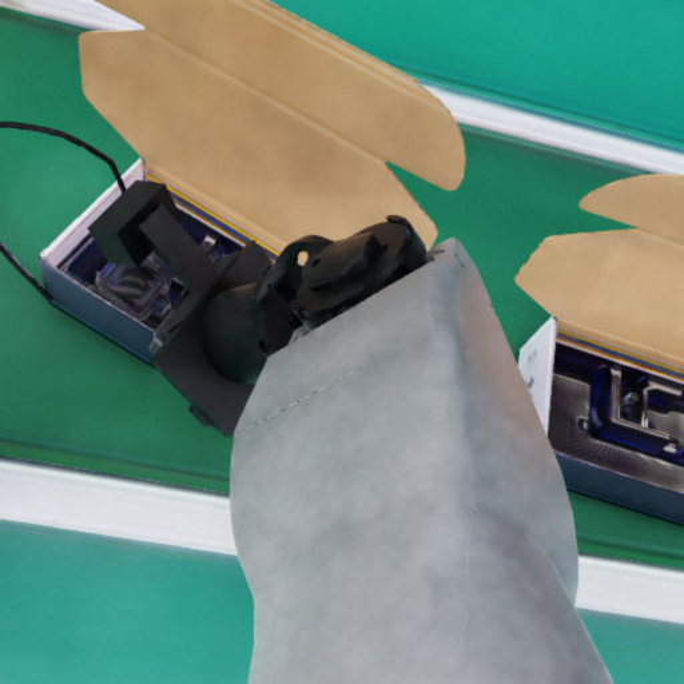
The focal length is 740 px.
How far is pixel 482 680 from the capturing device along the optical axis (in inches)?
5.81

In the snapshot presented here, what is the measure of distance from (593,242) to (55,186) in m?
0.425

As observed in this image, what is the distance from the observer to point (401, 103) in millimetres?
406

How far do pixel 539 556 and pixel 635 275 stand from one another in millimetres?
381

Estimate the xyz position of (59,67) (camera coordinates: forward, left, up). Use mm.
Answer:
(664, 255, 248)

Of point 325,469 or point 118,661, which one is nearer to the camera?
point 325,469

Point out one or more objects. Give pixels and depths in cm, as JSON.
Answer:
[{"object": "black cord", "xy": [71, 138], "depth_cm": 48.6}]

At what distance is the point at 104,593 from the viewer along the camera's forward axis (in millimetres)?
466

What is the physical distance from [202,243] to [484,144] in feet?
1.104

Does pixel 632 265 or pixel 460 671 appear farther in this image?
pixel 632 265

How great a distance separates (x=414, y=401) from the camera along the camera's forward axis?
0.213 metres

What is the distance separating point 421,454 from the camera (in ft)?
0.654

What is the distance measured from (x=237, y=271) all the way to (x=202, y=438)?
15.2 cm

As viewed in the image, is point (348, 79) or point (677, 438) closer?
point (348, 79)

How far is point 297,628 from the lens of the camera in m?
0.175

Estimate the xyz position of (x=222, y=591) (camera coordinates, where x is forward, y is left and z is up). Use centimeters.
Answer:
(48.3, 7.9, -16.4)

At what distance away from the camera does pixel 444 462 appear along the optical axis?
0.642ft

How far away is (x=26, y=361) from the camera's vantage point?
53.1cm
